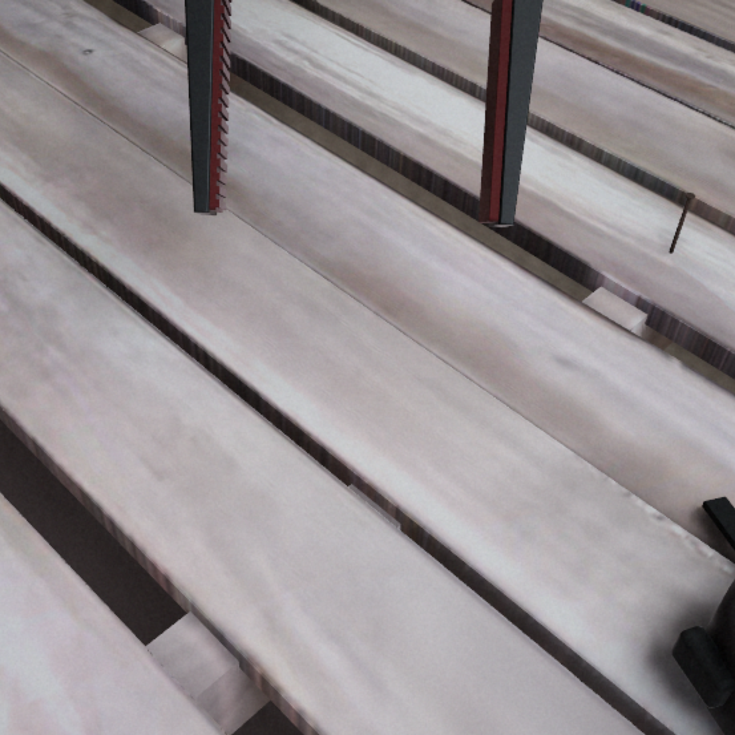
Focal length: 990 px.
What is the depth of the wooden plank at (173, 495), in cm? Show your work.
Real size ≈ 7.5 cm
Opposite edges: (127, 551), (249, 405)
Size in the image = √((249 − 127)² + (551 − 405)²) = 190 px
Depth = focal length × real size ÷ size in the image = 990 × 7.5 ÷ 190 = 39.1 cm
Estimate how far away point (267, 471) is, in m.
0.372
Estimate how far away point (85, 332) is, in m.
0.419
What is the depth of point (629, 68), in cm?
56.9
